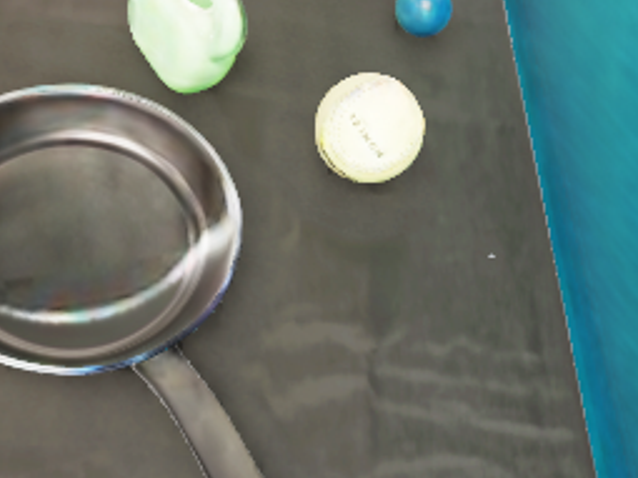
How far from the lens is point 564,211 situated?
2.547 feet

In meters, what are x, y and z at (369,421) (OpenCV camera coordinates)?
(0.038, 0.131, 0.622)

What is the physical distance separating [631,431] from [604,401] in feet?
0.164

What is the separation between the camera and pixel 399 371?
2.128ft

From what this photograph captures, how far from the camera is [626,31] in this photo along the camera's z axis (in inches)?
24.51

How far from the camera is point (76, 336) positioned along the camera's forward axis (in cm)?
58.5

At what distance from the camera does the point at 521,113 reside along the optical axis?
2.744 ft

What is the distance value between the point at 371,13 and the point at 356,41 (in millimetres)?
50

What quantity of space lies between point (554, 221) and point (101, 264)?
0.432 meters

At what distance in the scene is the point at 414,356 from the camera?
65.9 cm

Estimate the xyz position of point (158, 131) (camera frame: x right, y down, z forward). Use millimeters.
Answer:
(-130, -90, 663)

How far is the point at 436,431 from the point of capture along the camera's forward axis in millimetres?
633

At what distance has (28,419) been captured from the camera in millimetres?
554
